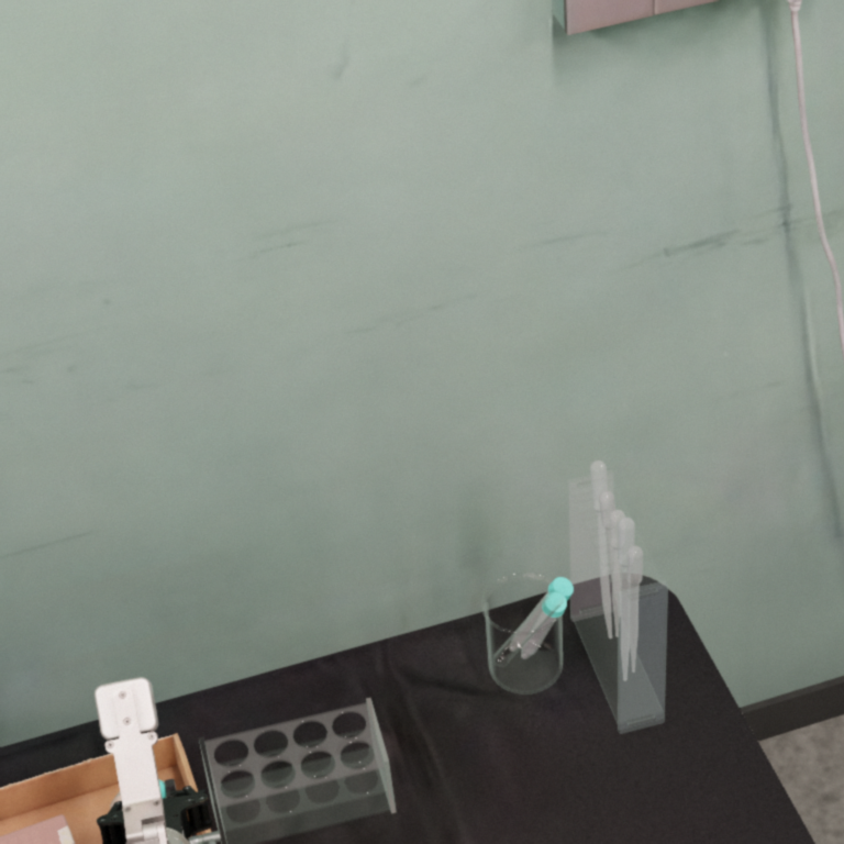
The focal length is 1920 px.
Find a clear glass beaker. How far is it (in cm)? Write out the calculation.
Location: (537, 648)
Edge pixels: (516, 572), (531, 693)
Size in pixels = √((531 − 516)² + (693 − 572)²) = 122 px
Physical size ≈ 11.4 cm
Depth = focal length × physical size / size in pixels = 1920 × 11.4 / 122 = 179.4 cm
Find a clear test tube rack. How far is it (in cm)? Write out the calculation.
Location: (309, 787)
Edge pixels: (209, 794), (386, 754)
Size in pixels = √((386 − 209)² + (794 − 754)²) = 181 px
Physical size ≈ 15.4 cm
Depth = focal length × physical size / size in pixels = 1920 × 15.4 / 181 = 163.4 cm
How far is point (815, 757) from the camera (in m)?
2.676
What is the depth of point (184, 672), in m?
2.206
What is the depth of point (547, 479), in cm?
221.5
